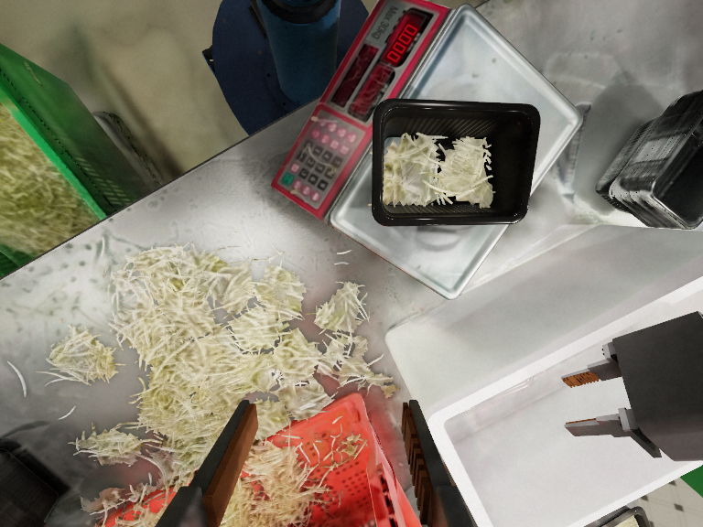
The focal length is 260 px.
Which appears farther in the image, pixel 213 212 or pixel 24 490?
pixel 24 490

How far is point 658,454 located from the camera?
252mm

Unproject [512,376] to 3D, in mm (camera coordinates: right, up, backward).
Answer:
(184, -129, -296)

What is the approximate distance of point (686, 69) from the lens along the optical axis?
0.446m

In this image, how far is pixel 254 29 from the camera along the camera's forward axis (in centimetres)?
76.4

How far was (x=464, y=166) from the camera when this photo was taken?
1.064ft

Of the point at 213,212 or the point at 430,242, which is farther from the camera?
the point at 213,212

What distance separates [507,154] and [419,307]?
28.4cm

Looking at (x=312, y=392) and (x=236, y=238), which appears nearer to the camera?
(x=236, y=238)

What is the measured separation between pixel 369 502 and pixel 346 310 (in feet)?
1.471

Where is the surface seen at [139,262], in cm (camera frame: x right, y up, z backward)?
(-32.5, 0.2, -39.7)

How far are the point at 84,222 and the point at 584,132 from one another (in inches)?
45.32

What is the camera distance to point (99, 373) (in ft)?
1.400

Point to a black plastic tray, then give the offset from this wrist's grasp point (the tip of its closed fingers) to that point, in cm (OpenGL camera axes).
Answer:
(494, 119), offset (16.6, 22.7, -16.1)

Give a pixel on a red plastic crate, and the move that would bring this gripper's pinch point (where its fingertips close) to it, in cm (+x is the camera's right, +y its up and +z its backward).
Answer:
(360, 487), offset (2.9, -40.3, -42.8)

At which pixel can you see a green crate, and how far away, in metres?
[63, 117], 0.670 metres

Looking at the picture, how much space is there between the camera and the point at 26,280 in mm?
394

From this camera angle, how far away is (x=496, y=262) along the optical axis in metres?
0.484

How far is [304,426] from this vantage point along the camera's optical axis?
49.6 cm

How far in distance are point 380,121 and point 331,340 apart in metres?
0.362
